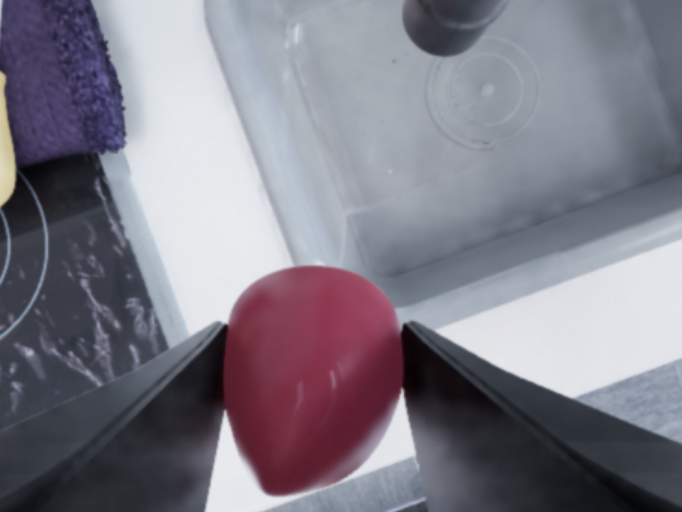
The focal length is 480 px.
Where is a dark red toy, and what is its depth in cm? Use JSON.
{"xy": [286, 389], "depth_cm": 8.2}
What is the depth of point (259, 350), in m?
0.09
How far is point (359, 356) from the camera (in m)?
0.09
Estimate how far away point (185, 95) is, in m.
0.20
